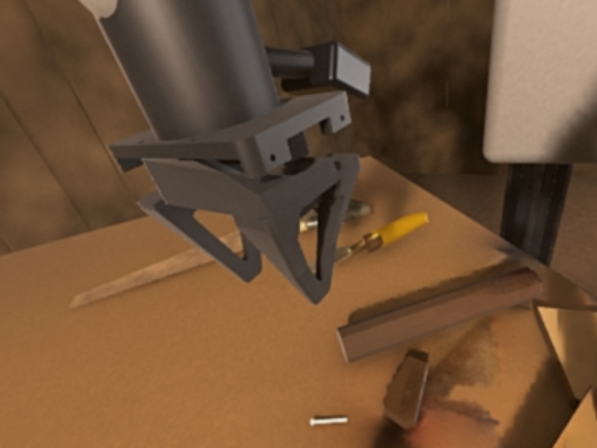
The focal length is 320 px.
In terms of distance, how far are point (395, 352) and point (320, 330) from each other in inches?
3.50

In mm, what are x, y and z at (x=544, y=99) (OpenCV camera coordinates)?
(329, -162, 402)

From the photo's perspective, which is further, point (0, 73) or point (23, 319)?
point (0, 73)

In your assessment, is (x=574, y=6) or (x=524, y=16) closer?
(x=574, y=6)

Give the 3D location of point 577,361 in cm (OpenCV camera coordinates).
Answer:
(23.4, 11.6, 23.3)

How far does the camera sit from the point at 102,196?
4.315 ft

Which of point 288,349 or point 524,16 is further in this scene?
point 524,16

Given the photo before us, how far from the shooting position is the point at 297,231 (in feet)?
0.436

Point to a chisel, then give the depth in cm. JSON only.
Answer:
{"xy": [400, 226], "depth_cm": 45.9}

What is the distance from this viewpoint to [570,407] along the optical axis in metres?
0.218

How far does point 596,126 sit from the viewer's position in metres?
0.382

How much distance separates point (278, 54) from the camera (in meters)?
0.170

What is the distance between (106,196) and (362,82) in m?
1.347

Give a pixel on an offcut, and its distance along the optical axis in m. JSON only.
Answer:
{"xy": [410, 379], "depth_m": 0.264}

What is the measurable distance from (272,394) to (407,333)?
0.144 metres

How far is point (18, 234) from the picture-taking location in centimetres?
112.1

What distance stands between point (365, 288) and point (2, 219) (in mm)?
1185

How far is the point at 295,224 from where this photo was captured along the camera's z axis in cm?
12.8

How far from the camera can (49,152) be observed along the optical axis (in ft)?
3.889
